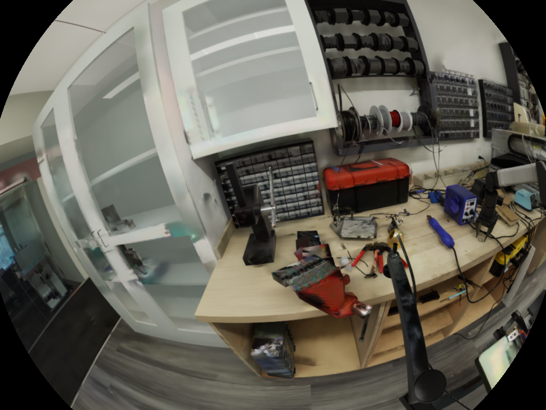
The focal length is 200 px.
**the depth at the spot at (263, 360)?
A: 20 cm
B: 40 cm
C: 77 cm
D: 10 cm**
C

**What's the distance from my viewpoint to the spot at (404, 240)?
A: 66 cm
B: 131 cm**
A

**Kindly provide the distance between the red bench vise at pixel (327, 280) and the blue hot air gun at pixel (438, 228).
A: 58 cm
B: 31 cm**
A

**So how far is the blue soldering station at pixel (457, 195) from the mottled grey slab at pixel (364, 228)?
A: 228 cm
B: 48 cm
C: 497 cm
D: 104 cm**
B

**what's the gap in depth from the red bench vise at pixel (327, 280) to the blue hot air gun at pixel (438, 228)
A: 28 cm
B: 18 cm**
B

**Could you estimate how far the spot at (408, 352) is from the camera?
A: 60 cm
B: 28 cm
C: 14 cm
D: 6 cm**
C

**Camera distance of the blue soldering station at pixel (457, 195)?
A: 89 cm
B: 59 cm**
B

